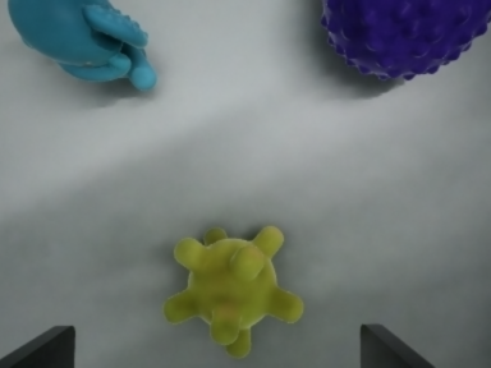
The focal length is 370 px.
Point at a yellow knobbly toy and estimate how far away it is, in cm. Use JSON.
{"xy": [237, 304], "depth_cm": 18.3}
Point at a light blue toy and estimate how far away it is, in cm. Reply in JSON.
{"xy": [86, 27], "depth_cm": 15.0}
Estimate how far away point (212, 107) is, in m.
0.233
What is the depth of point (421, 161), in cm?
23.5
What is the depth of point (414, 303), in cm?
24.2
